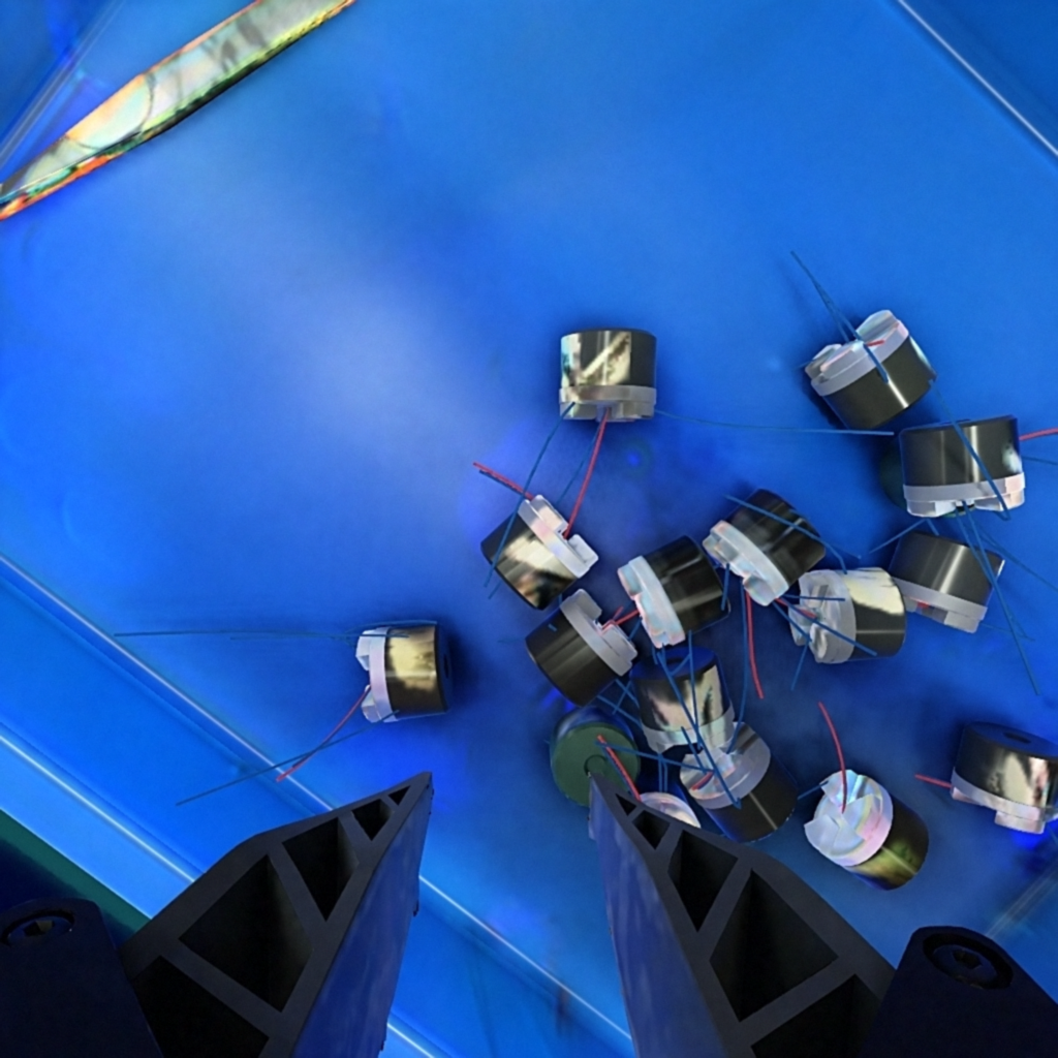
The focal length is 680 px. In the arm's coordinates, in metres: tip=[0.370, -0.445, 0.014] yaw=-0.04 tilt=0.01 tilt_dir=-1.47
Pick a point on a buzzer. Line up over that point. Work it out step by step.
Buzzer: at (945, 471)
Where the gripper would land: (511, 723)
Offset right in the image ~ 0.078 m
Offset up in the image ~ 0.062 m
Image right, in the arm's axes = (cos(yaw), sin(yaw)) = (cos(-0.04), sin(-0.04)) = (0.999, -0.040)
Image up, in the arm's axes = (-sin(yaw), cos(yaw)) = (0.040, 0.999)
Move = offset right * image right + offset up * image up = 0.078 * (0.999, -0.040) + 0.062 * (0.040, 0.999) = (0.080, 0.059) m
Goal = tip + move = (0.370, -0.445) + (0.080, 0.059) = (0.450, -0.386) m
Length of the move = sqrt(0.080**2 + 0.059**2) = 0.099 m
Lined up before moving (within 0.02 m)? 0.099 >= 0.02, so no
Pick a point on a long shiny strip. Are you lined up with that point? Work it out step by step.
Long shiny strip: at (149, 109)
Where the gripper would land: (511, 723)
Offset right in the image ~ -0.079 m
Offset up in the image ~ 0.129 m
Image right, in the arm's axes = (cos(yaw), sin(yaw)) = (cos(-0.04), sin(-0.04)) = (0.999, -0.040)
Image up, in the arm's axes = (-sin(yaw), cos(yaw)) = (0.040, 0.999)
Move = offset right * image right + offset up * image up = -0.079 * (0.999, -0.040) + 0.129 * (0.040, 0.999) = (-0.074, 0.132) m
Goal = tip + move = (0.370, -0.445) + (-0.074, 0.132) = (0.296, -0.313) m
Length of the move = sqrt((-0.074)**2 + 0.132**2) = 0.151 m
Lined up (within 0.02 m)? 0.151 >= 0.02, so no
